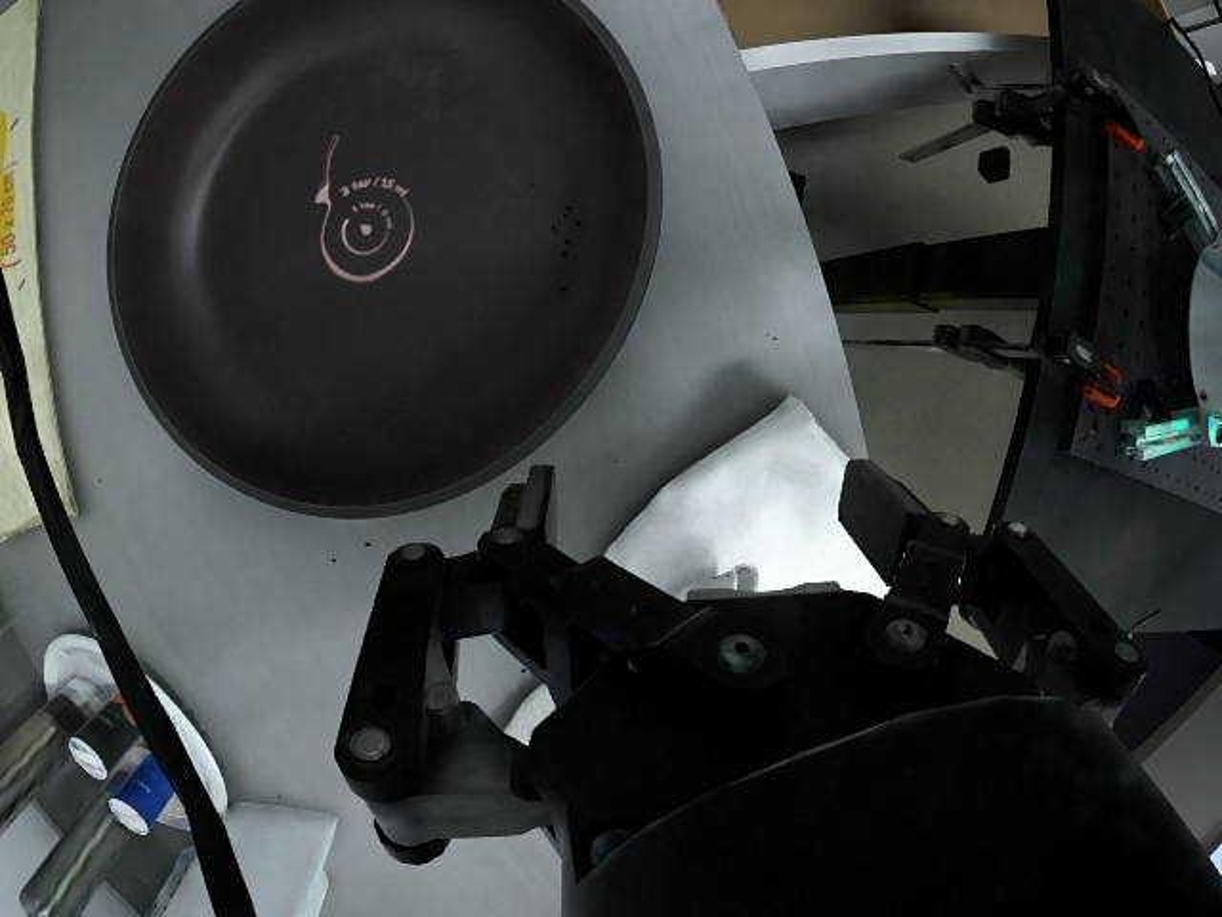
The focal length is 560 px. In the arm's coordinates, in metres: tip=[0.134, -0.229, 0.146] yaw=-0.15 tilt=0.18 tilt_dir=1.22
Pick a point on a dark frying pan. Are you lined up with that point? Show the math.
Dark frying pan: at (415, 224)
Where the gripper would land: (637, 406)
Error right in the image: about -0.124 m
Error up in the image: about 0.108 m
Image right, in the arm's axes = (cos(yaw), sin(yaw)) = (cos(-0.15), sin(-0.15)) = (0.989, -0.149)
Image up, in the arm's axes = (-sin(yaw), cos(yaw)) = (0.149, 0.989)
Move = error right * image right + error up * image up = -0.124 * (0.989, -0.149) + 0.108 * (0.149, 0.989) = (-0.107, 0.125) m
Goal = tip + move = (0.134, -0.229) + (-0.107, 0.125) = (0.027, -0.104) m
Distance to move = sqrt((-0.107)^2 + 0.125^2) = 0.165 m
Lined up (within 0.02 m)? 0.165 >= 0.02, so no
